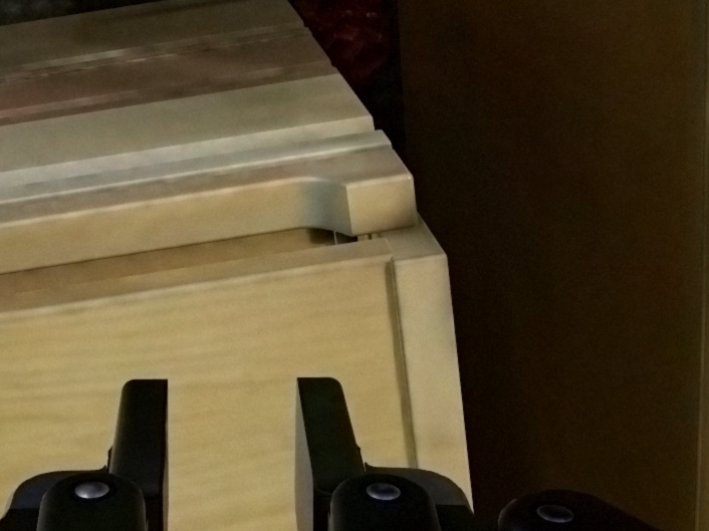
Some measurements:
### Verify: TCP axis passes within 0.018 m of the surface at 130,232. Answer yes or no.
No.

### Left or right of the gripper: the surface at 267,274?
Right.

### From the wrist camera, does the surface at 584,356 show up left or right of the gripper?
Right.

### Along the tool's pointing axis, how far past the tip is the surface at 584,356?
0.338 m.

